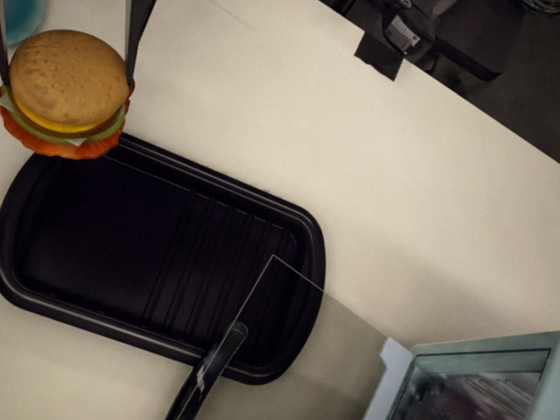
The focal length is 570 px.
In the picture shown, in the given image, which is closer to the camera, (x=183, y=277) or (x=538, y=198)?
(x=183, y=277)

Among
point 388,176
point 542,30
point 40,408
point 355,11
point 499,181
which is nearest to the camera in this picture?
point 40,408

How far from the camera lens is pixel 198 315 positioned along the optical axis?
47.1 centimetres

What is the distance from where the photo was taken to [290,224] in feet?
1.64

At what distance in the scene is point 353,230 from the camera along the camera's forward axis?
54.1cm

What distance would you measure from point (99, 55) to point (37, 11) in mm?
183

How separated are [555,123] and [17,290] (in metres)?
1.70

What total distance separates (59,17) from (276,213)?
0.835 ft

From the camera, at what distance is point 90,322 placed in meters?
0.42

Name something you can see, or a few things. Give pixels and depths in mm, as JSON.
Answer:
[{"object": "toy hamburger", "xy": [72, 88], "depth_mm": 339}]

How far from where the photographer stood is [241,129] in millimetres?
530

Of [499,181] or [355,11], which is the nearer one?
[499,181]

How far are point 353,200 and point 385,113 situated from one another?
105mm

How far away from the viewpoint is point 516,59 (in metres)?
1.75

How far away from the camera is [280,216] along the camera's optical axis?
19.25 inches

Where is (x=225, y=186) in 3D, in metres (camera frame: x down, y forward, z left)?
(-0.019, 0.475, 0.045)

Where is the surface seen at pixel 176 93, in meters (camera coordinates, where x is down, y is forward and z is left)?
(-0.105, 0.519, 0.093)

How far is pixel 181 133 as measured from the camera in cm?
51.0
